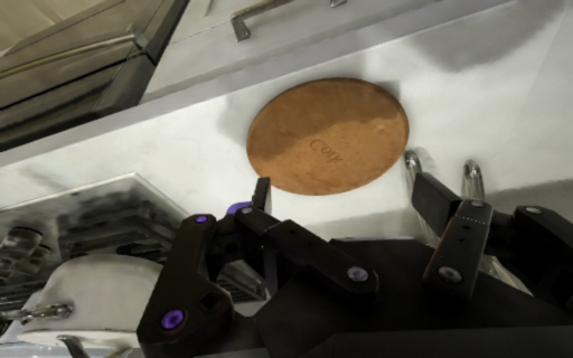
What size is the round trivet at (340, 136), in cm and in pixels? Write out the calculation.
Actual span ~ 17.7 cm
Edge pixels: (247, 136), (408, 136)
Apparent span = 408 - 247 = 161 px
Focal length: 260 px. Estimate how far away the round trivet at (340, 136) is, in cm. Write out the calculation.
Depth = focal length * actual span / apparent span = 260 * 17.7 / 161 = 28.6 cm
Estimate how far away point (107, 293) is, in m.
0.376
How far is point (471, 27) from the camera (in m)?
0.210
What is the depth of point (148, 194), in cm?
37.6
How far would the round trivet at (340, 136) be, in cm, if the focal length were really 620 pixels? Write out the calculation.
Depth = focal length * actual span / apparent span = 620 * 17.7 / 161 = 68.2 cm
